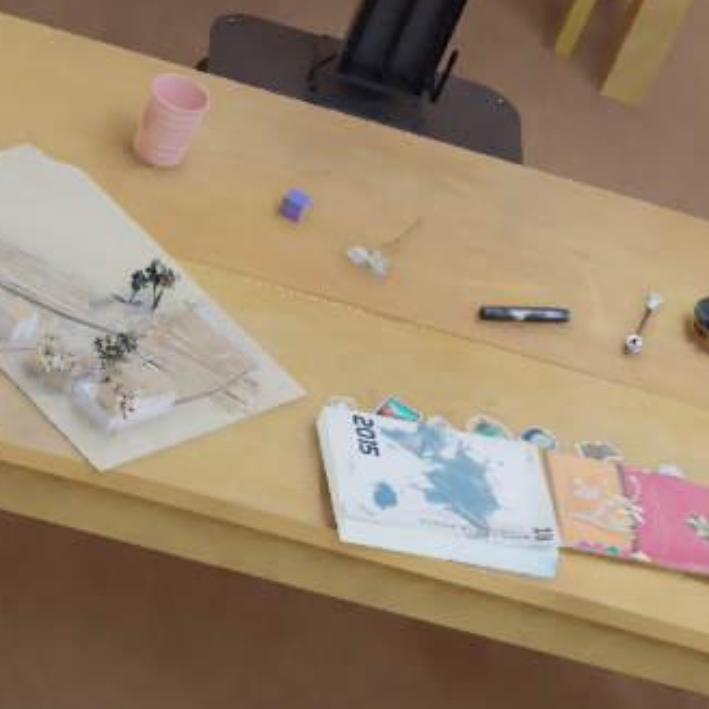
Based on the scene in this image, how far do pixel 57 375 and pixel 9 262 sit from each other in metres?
0.217

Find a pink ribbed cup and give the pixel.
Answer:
(169, 139)

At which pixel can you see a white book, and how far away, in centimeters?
(407, 478), 446.6 centimeters

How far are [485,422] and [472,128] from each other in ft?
4.200

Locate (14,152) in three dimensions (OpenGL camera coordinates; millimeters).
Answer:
(-431, 256, -4734)

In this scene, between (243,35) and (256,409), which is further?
(243,35)

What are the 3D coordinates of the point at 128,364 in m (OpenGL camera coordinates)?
(-0.268, -0.012, -4.428)

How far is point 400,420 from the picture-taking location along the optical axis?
14.921 ft

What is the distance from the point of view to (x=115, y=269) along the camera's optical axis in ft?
15.179

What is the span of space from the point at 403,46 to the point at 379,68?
50 millimetres

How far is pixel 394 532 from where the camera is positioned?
4.392m

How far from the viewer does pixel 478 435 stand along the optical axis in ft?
15.020

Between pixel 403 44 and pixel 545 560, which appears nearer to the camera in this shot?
pixel 545 560

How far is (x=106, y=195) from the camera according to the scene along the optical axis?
4734 mm

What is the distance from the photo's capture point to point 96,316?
453.1cm

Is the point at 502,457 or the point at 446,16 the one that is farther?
the point at 446,16

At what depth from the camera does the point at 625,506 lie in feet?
15.071

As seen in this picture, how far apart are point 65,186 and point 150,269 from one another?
0.223 m

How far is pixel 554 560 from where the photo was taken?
4456mm
